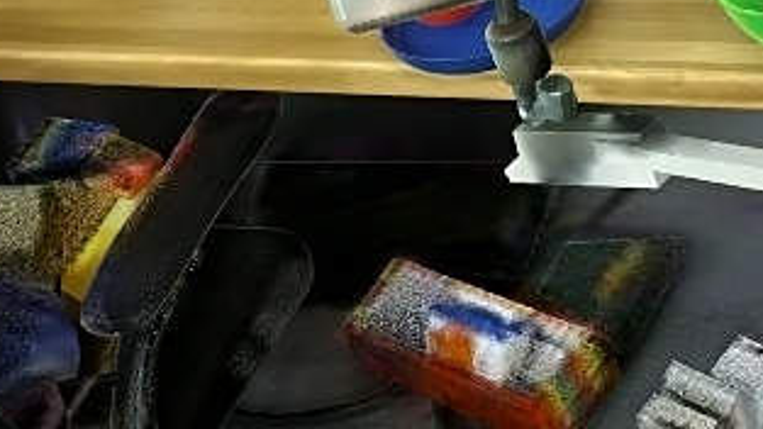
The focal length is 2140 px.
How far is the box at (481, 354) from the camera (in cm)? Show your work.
Real span ≈ 13.7 cm
Opposite edges: (460, 411), (504, 297)
Span in pixels = √((504 - 460)² + (411 - 297)²) = 122 px
Distance = focal length × real span / span in pixels = 2140 × 13.7 / 122 = 240.3 cm
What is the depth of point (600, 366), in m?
2.27
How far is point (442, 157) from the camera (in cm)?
274.1
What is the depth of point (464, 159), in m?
2.73
